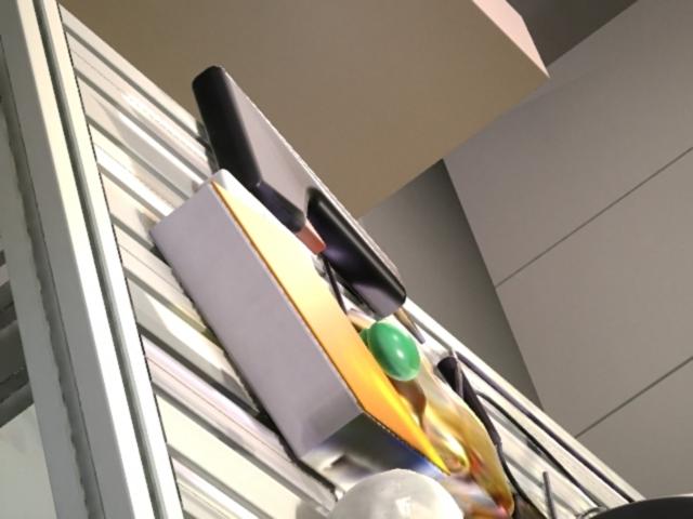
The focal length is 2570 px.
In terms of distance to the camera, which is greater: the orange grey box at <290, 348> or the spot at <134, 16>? The spot at <134, 16>
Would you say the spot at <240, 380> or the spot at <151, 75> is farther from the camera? The spot at <151, 75>
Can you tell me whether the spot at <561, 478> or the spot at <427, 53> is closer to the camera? The spot at <561, 478>
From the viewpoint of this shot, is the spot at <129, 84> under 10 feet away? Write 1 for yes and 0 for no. 1
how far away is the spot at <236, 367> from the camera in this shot 4.7 feet
